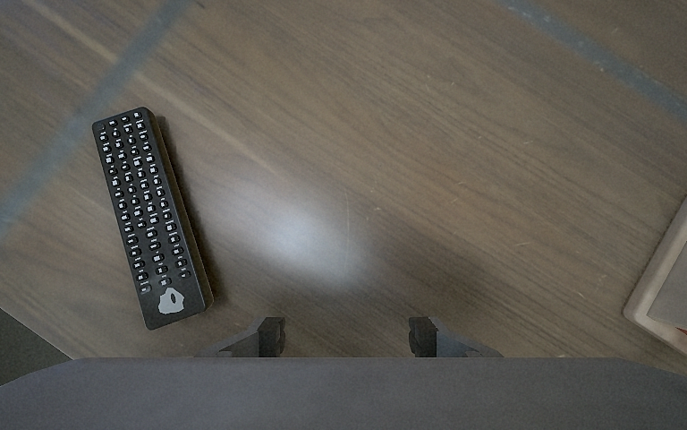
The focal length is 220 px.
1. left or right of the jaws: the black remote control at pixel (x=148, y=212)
Left.
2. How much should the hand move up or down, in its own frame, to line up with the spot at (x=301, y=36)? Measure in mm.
Up: 219 mm.
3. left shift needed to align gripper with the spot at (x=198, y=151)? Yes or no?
Yes.
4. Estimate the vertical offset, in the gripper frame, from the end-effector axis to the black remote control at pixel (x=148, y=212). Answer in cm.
Up: 6.4 cm.
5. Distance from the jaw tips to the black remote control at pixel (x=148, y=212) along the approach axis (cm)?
Around 4.2 cm.
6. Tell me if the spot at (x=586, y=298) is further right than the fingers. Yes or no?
Yes.
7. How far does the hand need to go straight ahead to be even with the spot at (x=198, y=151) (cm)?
Around 6.6 cm.
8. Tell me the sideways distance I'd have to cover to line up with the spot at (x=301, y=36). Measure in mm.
Left: 39 mm.
